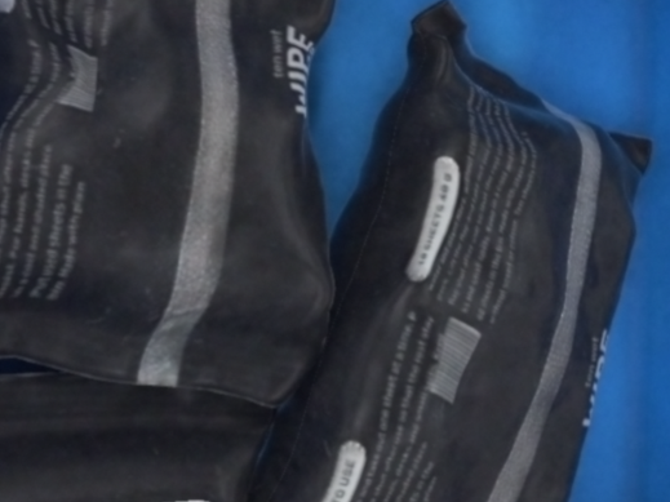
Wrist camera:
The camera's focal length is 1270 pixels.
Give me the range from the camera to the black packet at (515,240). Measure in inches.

10.0 in

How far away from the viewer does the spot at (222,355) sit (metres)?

0.240 m

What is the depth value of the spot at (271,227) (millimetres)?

232 mm

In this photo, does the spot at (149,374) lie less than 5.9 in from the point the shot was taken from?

Nope

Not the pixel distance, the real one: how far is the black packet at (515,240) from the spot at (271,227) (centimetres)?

5.3 cm

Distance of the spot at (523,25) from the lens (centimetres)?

30.6 cm

